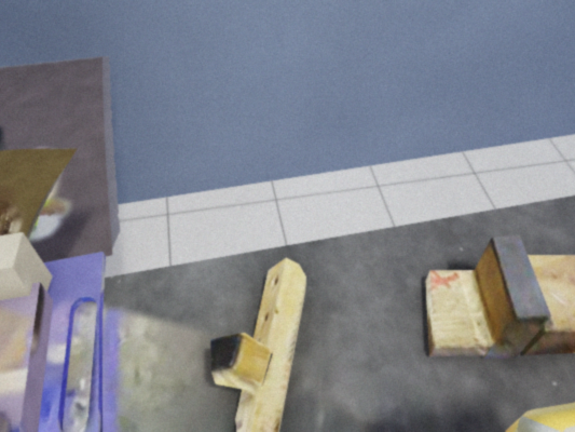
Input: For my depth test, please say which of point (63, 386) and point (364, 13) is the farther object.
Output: point (364, 13)
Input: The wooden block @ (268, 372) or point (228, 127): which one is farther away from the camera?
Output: point (228, 127)
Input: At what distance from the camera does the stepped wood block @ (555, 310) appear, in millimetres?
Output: approximately 236 mm
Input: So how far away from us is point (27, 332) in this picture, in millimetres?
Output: approximately 229 mm
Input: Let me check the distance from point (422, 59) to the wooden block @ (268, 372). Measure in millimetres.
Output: approximately 1168 mm
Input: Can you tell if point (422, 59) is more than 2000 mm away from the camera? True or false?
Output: false
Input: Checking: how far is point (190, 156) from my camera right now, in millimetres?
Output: approximately 1316 mm
